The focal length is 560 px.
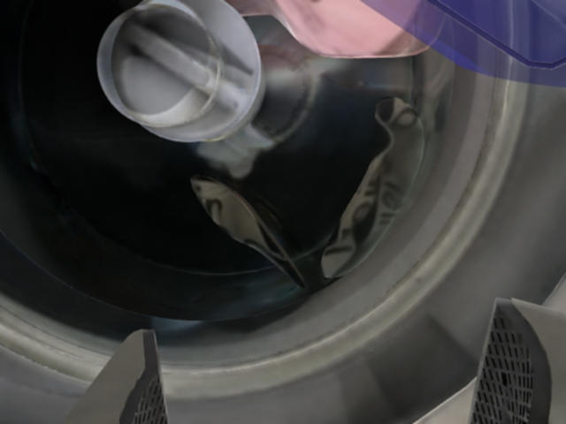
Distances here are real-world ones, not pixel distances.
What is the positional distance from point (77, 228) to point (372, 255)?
1.032 feet

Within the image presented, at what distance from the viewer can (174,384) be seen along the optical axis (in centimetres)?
34.2

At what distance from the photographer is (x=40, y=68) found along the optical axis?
54.9 centimetres

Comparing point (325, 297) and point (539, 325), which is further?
point (325, 297)

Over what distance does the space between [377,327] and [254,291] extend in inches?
8.70

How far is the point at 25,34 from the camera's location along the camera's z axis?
551 millimetres

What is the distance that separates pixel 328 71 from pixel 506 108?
0.838 feet

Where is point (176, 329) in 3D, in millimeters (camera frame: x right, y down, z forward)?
(-73, 81, 387)

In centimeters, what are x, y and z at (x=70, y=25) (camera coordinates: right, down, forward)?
(-20.6, -18.1, 54.4)

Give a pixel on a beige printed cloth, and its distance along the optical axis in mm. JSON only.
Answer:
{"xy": [370, 208], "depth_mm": 458}

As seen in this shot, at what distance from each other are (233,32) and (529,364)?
27.4 cm

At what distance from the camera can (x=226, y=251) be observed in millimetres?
603

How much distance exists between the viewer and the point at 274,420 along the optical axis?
0.32 metres

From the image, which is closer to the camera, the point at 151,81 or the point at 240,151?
the point at 151,81

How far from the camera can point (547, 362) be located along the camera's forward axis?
0.275 feet

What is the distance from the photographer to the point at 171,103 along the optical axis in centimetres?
33.0

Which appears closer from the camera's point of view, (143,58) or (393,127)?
(143,58)

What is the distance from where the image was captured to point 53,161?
56.6 centimetres
